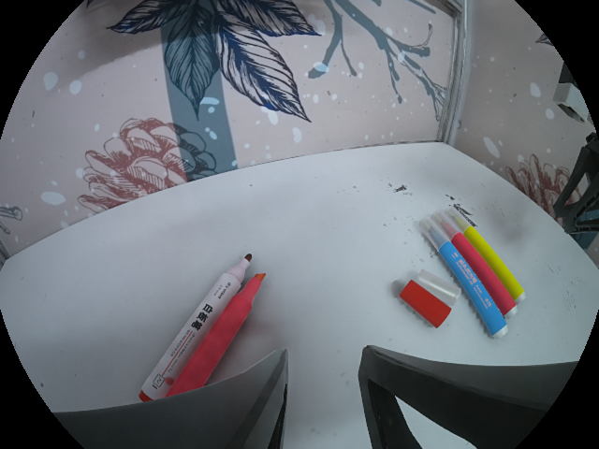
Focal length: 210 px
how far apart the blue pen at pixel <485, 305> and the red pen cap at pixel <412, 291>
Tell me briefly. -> Straight line: 6.8 cm.
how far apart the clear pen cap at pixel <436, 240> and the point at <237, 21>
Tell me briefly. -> Straight line: 38.0 cm.
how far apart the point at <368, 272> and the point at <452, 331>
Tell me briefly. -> Straight line: 8.3 cm.
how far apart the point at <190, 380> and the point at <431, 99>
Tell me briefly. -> Straight line: 65.9 cm.
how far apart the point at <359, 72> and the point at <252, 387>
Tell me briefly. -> Straight line: 45.1 cm.
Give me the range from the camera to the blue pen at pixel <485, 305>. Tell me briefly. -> About 11.1 cm from the camera.
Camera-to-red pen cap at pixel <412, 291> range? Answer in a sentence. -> I'd estimate 12.7 cm.
